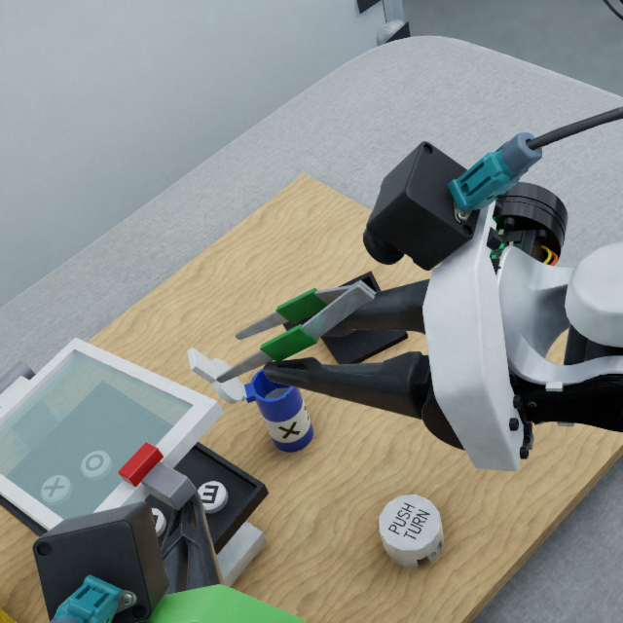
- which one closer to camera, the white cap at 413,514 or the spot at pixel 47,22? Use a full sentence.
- Of the white cap at 413,514 and the spot at pixel 47,22, the lower depth value goes to the white cap at 413,514.
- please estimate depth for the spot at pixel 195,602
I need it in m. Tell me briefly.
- The depth of the spot at pixel 195,602 is 0.267 meters.
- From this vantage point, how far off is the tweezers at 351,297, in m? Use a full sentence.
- The distance between the camera and the tweezers at 351,297 comes out to 0.372 meters.
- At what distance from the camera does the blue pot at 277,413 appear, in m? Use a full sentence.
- Relative to the camera, the blue pot at 277,413 sits at a depth of 0.512 meters.
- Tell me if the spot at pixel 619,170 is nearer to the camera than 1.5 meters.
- yes
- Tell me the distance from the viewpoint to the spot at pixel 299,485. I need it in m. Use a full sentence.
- Along the camera's viewing axis, the spot at pixel 299,485 is 0.528 meters out.
